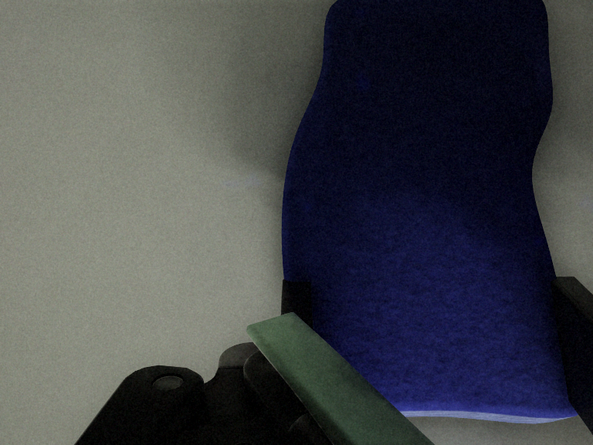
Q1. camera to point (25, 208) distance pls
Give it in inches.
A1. Approximately 7.6 inches.

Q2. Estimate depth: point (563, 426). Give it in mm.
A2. Approximately 171 millimetres.

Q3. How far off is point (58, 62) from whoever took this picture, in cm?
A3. Approximately 21.2 centimetres.

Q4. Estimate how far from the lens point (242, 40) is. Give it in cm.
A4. Approximately 21.5 centimetres.

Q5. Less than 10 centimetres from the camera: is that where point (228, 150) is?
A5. No.

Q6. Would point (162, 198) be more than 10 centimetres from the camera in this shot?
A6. Yes.

